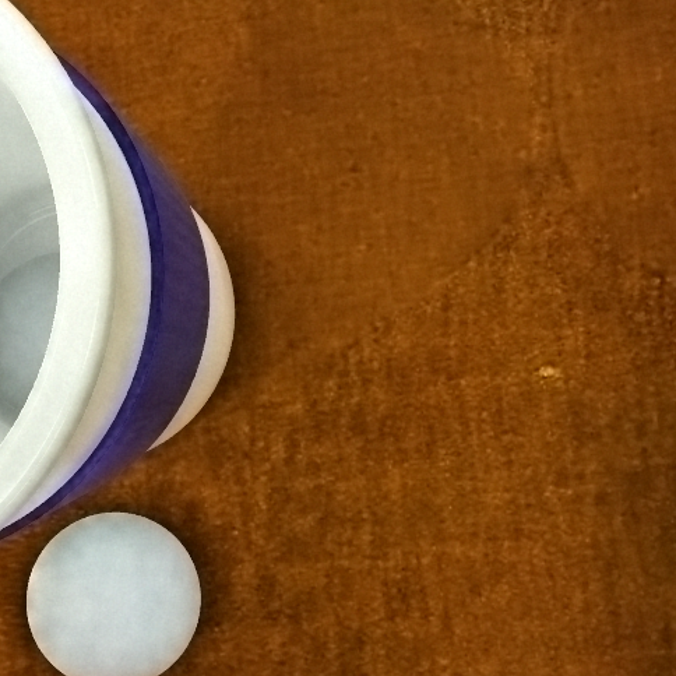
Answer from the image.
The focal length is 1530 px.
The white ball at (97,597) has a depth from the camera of 31.0 cm.
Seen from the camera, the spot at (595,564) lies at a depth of 33.3 cm.
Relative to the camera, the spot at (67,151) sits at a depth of 18.5 cm.
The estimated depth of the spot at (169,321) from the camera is 23.3 cm.
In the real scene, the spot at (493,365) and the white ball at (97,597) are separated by 9.9 cm, point to point.
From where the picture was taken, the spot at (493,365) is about 33.7 cm away.
